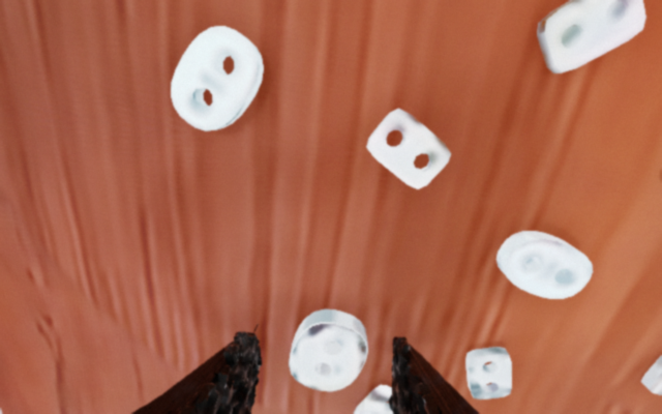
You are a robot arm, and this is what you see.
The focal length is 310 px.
Between the white rectangular block at (579, 20) and the white oval disc at (197, 65), how far is it (inches)? Answer in JSON.
Answer: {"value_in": 3.1}
Tell me the distance from the camera to the white oval disc at (197, 65). (in inches) Answer in JSON.
Answer: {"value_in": 2.6}
camera to the point at (428, 175) distance pls
(in inches) Answer in JSON.
Answer: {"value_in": 2.9}
Between the point at (391, 113) and the point at (220, 37), how far is it (inches)? Answer in JSON.
Answer: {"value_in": 1.5}
Find how much deeper the point at (357, 410) is than the white rectangular block at (579, 20) in this image. (in inches) Answer in JSON.
Answer: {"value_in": 1.7}
I need to know: is the point at (521, 282) over 1 in from the camera? Answer in JSON.
Answer: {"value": true}
